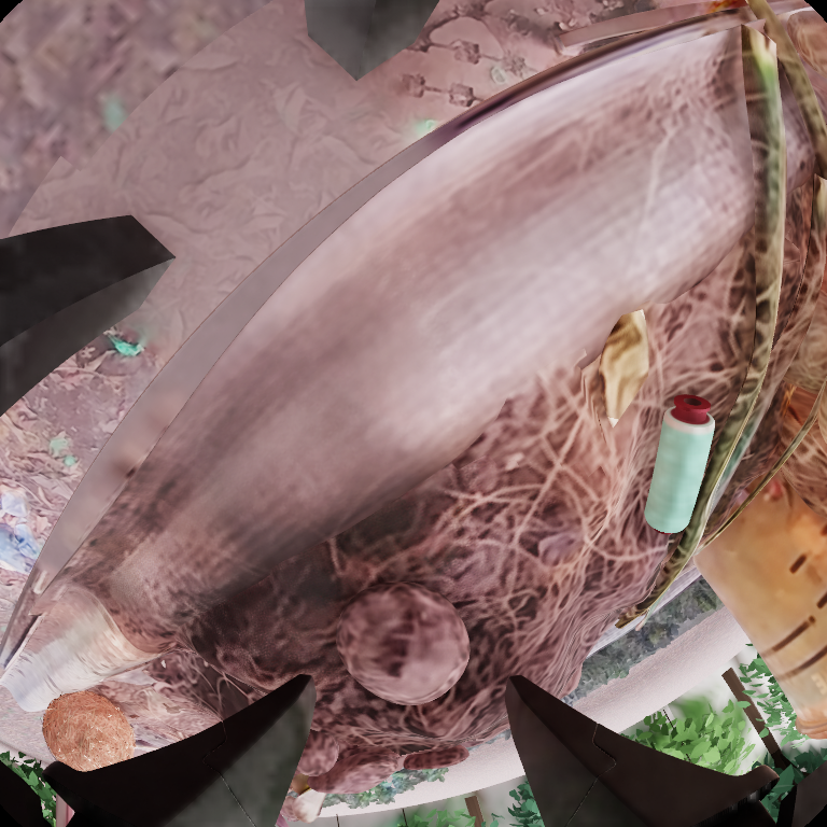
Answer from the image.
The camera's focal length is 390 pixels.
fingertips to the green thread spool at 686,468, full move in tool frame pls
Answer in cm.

Go 9.5 centimetres right, 5.8 centimetres up and 2.4 centimetres forward.

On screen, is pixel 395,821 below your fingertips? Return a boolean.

True.

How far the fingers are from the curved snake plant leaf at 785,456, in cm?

Distance is 18.9 centimetres.

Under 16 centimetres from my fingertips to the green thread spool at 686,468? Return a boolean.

true

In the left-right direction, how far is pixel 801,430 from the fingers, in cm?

About 17.2 centimetres right, I think.

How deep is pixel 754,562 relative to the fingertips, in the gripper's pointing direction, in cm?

Still 6.8 centimetres.

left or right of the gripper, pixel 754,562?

Right for pixel 754,562.

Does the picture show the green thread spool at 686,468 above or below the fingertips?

In the picture, the green thread spool at 686,468 is above the fingertips.

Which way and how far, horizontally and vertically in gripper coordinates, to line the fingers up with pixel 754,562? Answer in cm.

To center pixel 754,562 on the tool axis, the gripper moves 21.1 centimetres right and 2.0 centimetres down.

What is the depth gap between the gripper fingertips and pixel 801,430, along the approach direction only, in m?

0.026 metres along the approach axis.

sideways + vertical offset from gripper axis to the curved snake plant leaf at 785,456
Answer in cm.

The in-plane displacement from the gripper axis to the curved snake plant leaf at 785,456 amounts to 17.7 centimetres right and 5.6 centimetres up.

